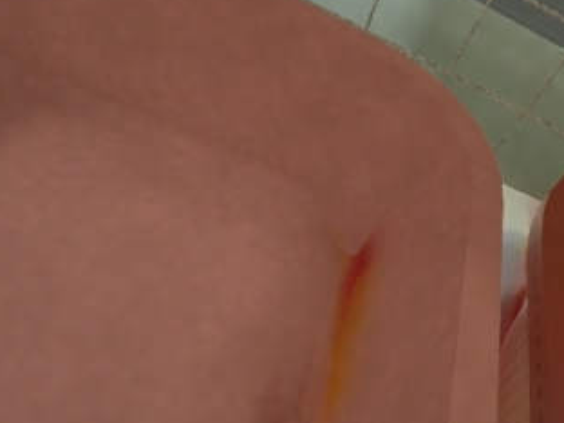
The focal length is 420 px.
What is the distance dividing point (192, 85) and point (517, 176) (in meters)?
0.257

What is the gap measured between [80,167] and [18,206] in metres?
0.031

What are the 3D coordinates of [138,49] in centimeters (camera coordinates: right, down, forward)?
(-5.8, -7.7, 23.5)

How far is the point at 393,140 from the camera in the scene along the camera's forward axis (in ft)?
0.657

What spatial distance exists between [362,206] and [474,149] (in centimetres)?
7.2

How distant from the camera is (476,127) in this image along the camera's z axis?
0.173 metres

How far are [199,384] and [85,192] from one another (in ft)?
0.346

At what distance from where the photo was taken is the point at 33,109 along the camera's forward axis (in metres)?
0.253

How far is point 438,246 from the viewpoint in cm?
14.9

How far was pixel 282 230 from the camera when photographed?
0.230m

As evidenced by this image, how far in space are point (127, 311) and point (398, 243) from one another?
0.117 meters

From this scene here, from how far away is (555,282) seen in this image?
0.128 metres

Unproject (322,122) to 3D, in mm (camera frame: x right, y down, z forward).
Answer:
(29, -46, 220)

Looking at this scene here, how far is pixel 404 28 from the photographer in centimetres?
41.8

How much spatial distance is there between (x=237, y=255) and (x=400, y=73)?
4.63 inches

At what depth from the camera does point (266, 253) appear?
220 millimetres

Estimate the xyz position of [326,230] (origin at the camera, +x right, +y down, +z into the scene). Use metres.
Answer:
(0.032, 0.011, 0.233)

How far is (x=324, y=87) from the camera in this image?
0.691 feet
